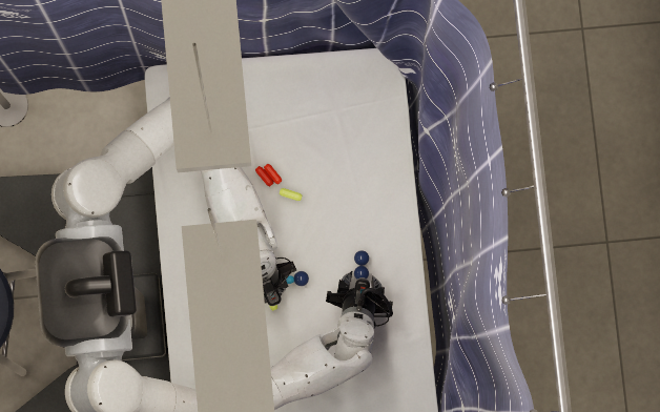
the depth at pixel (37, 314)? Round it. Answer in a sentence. The camera is 4.5 m from pixel (37, 314).
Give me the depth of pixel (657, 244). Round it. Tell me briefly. Roughly 4.6 m from the viewpoint.
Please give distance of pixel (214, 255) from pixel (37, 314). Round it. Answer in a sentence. The distance is about 2.3 m.
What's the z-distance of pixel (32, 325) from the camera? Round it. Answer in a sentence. It's about 4.5 m away.
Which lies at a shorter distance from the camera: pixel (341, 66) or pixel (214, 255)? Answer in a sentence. Pixel (214, 255) is nearer.
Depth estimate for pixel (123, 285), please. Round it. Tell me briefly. About 3.2 m from the camera.
